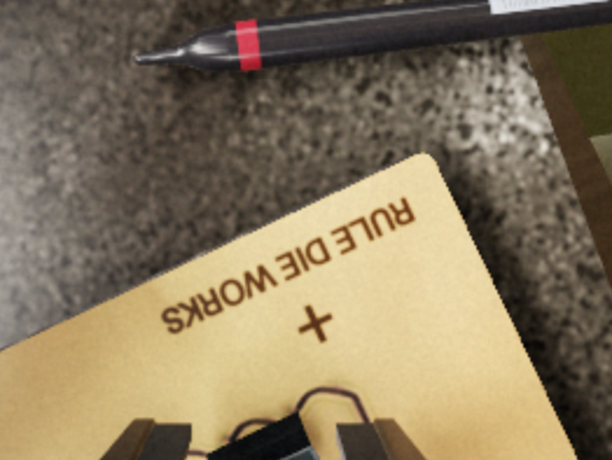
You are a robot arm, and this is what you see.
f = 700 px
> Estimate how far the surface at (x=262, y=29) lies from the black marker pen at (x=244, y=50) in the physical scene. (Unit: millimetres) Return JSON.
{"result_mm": 7}
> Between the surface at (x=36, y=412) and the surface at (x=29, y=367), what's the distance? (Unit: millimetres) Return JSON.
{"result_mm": 11}
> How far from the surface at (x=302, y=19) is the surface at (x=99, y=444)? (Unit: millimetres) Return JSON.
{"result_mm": 113}
